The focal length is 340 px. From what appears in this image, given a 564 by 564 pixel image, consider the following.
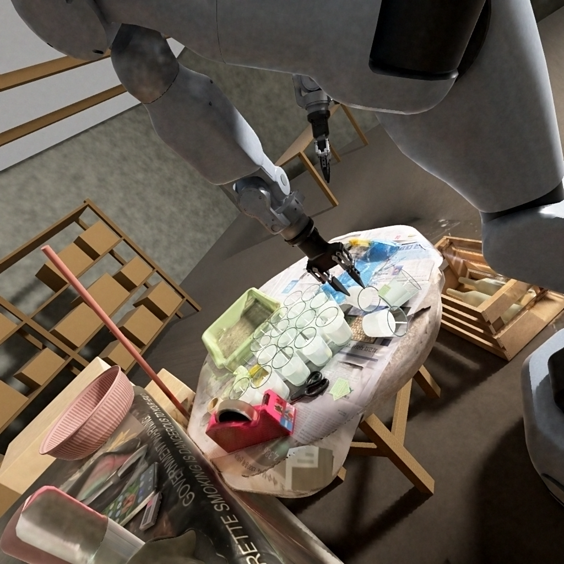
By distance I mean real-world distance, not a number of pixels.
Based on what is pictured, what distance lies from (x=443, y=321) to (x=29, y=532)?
1563mm

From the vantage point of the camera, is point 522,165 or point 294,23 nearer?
point 294,23

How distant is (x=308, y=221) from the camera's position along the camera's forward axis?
655 millimetres

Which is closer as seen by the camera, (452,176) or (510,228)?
(452,176)

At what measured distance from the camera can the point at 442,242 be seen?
64.38 inches

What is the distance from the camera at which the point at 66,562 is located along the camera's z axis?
40.2cm

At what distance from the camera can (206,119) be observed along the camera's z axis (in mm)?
451

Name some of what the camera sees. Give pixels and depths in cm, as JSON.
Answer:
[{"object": "blue mesh bag", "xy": [374, 253], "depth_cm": 111.5}, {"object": "pink tape dispenser", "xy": [261, 430], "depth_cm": 76.8}, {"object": "pink colander", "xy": [75, 422], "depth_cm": 102.2}, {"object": "black scissors", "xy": [319, 381], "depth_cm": 81.2}]

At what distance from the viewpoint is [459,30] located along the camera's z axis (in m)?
0.298

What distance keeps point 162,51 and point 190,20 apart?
0.102m

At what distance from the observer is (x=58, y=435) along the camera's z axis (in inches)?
38.11

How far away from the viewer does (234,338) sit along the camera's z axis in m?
1.319

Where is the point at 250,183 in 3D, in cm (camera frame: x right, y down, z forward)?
(-5.4, -17.2, 59.2)

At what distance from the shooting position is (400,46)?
0.308 m

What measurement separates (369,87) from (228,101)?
0.792 ft

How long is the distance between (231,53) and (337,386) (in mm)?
658

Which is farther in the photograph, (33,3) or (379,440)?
(379,440)

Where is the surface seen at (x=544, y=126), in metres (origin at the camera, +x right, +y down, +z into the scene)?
(0.346, -0.204, 0.447)
